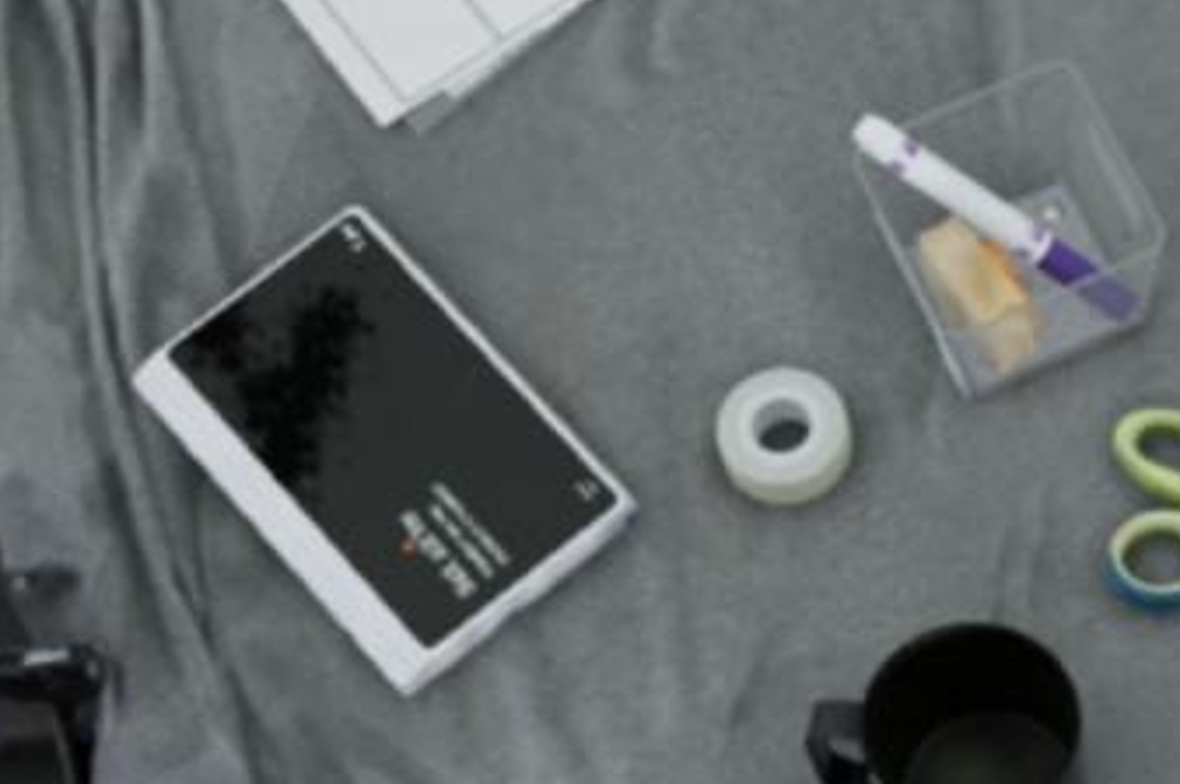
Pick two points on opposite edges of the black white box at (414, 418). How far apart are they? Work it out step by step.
True size: about 12.3 cm
Endpoints: (270, 545), (493, 350)
Size in pixels = sqrt((493 - 270)^2 + (545 - 350)^2) = 296 px
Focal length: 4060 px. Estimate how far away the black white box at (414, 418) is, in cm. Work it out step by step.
Depth = focal length * true size / size in pixels = 4060 * 12.3 / 296 = 168.7 cm
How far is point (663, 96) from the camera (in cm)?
175.8
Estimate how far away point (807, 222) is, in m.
1.732
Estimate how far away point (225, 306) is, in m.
1.709
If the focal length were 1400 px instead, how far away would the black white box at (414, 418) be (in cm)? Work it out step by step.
Depth = focal length * true size / size in pixels = 1400 * 12.3 / 296 = 58.2 cm
